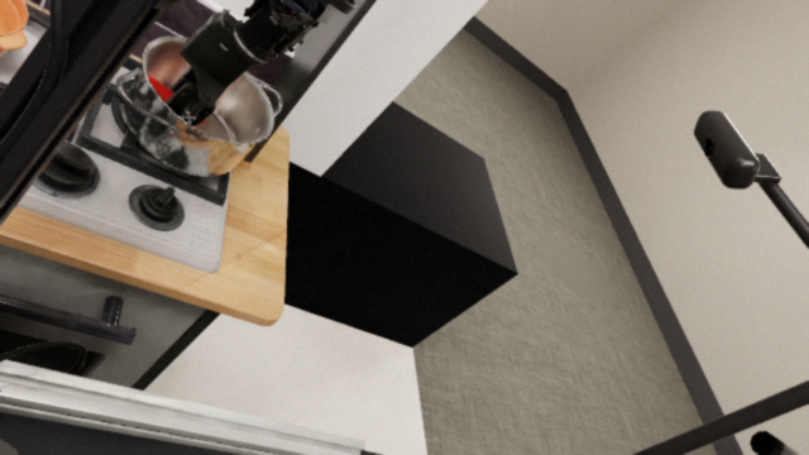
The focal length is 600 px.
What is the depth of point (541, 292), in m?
2.353
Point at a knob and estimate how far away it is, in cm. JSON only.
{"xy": [158, 201], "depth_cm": 51.4}
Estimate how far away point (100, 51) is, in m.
0.200
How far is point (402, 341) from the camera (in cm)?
154.6
